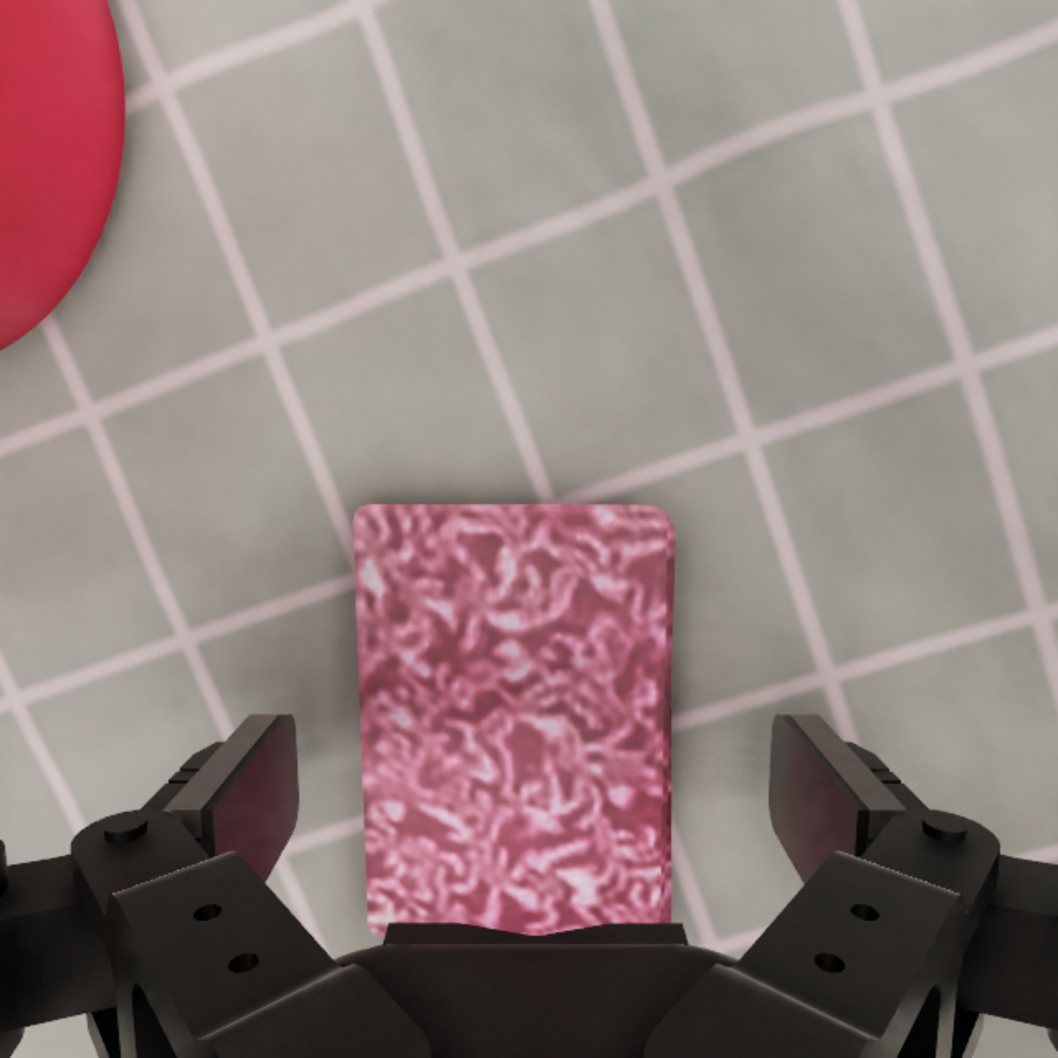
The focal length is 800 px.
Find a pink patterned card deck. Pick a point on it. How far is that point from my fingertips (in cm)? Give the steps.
Where the fingertips would meet: pixel (533, 750), depth ~ 15.0 cm
Pink patterned card deck: pixel (467, 710), depth ~ 14.9 cm
Forward = object depth - fingertip depth = 14.9 - 15.0 = -0.1 cm
Right of the fingertips ~ -1.2 cm
Down from the fingertips ~ -0.8 cm
Total distance = sqrt(forward**2 + right**2 + down**2) = sqrt((-0.1)**2 + (-1.2)**2 + (-0.8)**2) = 1.4 cm
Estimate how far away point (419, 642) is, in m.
0.15
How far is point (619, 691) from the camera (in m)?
0.15
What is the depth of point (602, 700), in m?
0.15
